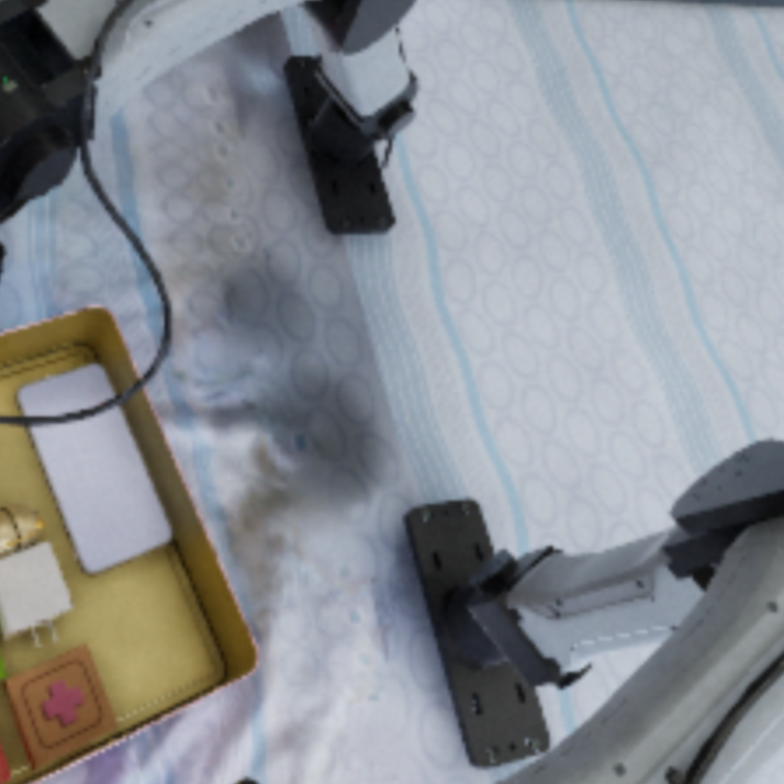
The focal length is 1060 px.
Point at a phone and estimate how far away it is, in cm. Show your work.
Location: (85, 491)
Edges: (56, 504), (146, 468)
Span in pixels = sqrt((146 - 56)**2 + (504 - 468)**2) = 97 px
Actual span ~ 7.4 cm
Distance = focal length * actual span / span in pixels = 1060 * 7.4 / 97 = 80.9 cm
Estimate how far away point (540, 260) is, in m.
1.079
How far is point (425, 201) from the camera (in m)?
1.067
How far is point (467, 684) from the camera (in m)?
0.816
